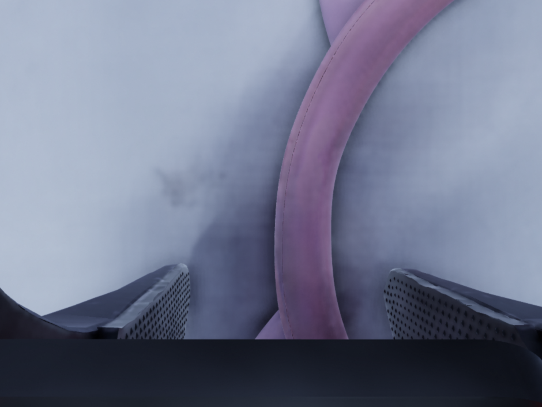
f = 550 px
Measured at the fingertips, my distance to point (x=410, y=190) is 0.05 metres.
Straight-line range from the fingertips to point (x=246, y=29): 0.07 metres.
